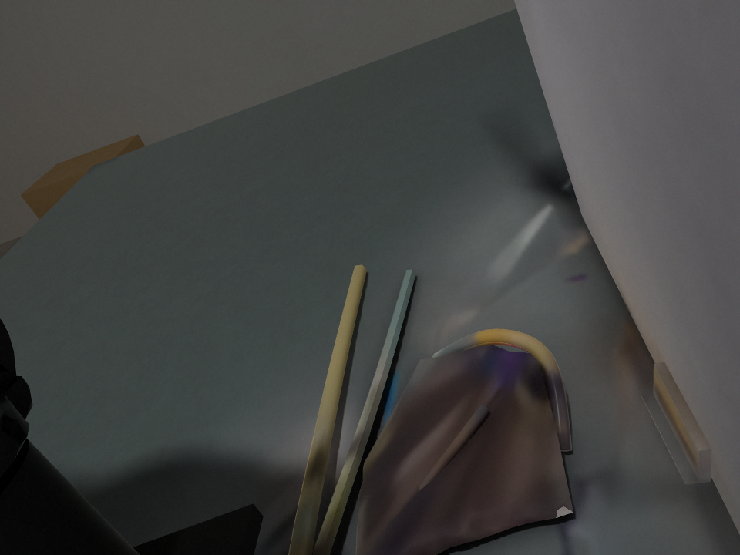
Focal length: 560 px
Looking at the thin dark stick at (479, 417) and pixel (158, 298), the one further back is pixel (158, 298).
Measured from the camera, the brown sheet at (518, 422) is 29.4 centimeters away.
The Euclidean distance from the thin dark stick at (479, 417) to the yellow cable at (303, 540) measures 11.0 centimeters.
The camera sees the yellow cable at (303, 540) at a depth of 28.2 centimeters.
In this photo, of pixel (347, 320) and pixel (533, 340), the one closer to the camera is pixel (533, 340).
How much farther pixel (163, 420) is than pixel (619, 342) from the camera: 9.0 centimeters.
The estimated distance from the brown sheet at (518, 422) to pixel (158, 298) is 43.7 centimeters.
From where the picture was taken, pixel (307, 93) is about 108.3 centimeters away.
